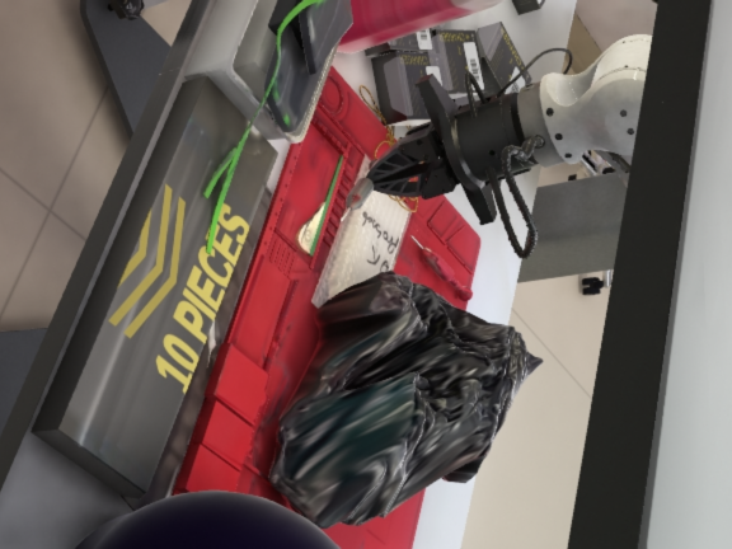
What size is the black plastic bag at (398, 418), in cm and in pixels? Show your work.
Physical size: about 18.4 cm
Edges: (302, 373), (483, 458)
Apparent size = sqrt((483 - 302)^2 + (458 - 373)^2) = 200 px
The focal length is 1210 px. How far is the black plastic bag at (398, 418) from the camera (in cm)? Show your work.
Distance = focal length * physical size / apparent size = 1210 * 18.4 / 200 = 111.3 cm
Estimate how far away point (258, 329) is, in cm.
108.8
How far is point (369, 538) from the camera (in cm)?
117.8
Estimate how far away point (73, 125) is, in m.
2.062
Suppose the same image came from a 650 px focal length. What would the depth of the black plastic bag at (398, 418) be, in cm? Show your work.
Distance = focal length * physical size / apparent size = 650 * 18.4 / 200 = 59.8 cm
